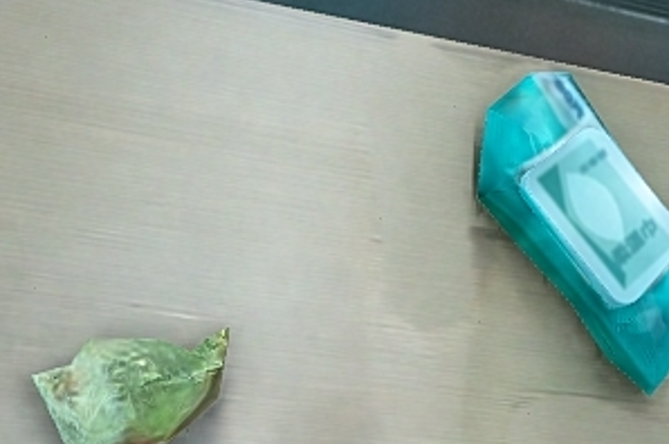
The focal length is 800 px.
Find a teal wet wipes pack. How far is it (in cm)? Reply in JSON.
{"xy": [544, 153], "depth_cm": 48.0}
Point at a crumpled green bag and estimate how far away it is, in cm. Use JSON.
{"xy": [84, 402], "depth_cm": 40.2}
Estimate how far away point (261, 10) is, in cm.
50.5
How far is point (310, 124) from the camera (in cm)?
49.9
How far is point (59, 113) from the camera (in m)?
0.465
